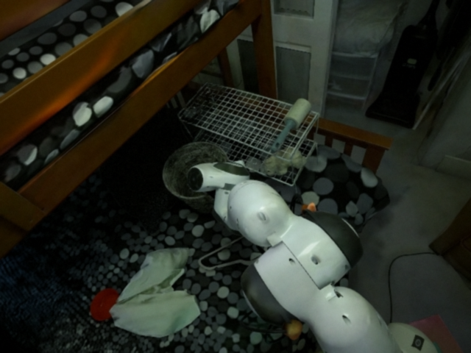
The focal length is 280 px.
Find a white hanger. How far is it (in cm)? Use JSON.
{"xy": [220, 265], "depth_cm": 113.7}
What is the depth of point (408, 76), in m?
2.24
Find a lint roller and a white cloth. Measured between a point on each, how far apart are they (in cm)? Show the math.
Lint roller: pixel (299, 106), depth ≈ 102.7 cm
White cloth: pixel (159, 312), depth ≈ 104.5 cm
Difference across the image ≈ 93.5 cm
Depth difference = 104.5 - 102.7 = 1.8 cm
Distance = sqrt(difference across the image^2 + depth difference^2) = sqrt(93.5^2 + 1.8^2) = 93.5 cm
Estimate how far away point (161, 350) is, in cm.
100.1
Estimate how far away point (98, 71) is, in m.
0.62
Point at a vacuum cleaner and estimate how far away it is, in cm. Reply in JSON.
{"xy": [411, 44], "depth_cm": 208.6}
